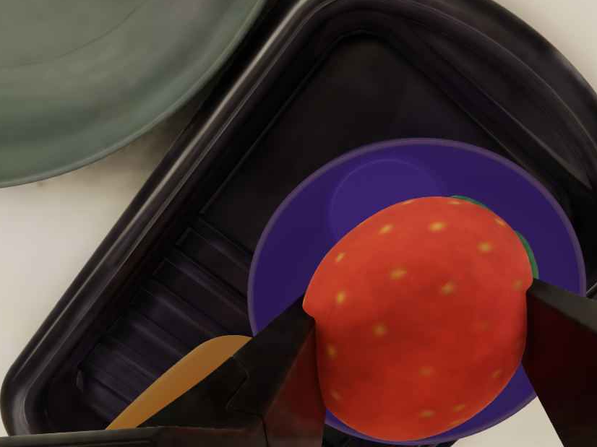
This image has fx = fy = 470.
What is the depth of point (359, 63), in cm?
17.4
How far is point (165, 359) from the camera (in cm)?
20.9
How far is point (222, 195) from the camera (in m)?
0.188
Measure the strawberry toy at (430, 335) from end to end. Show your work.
Real span ≈ 4.5 cm
Edge pixels: (402, 202), (450, 428)
Span in pixels = √((450 − 402)² + (428 − 202)²) = 231 px
